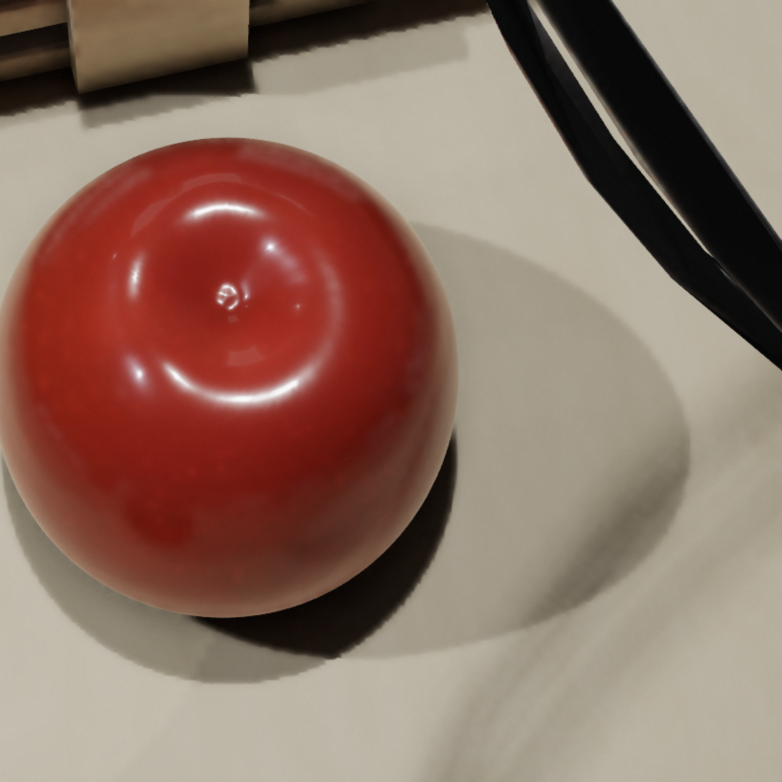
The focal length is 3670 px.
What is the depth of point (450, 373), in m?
0.58
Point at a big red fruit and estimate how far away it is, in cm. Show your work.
Pixel: (151, 386)
Endpoints: (225, 138), (225, 616)
Apparent size = 616 − 138 = 478 px
Physical size ≈ 7.5 cm
Distance = focal length × physical size / apparent size = 3670 × 7.5 / 478 = 57.6 cm
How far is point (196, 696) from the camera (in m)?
0.61
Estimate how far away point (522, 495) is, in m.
0.62
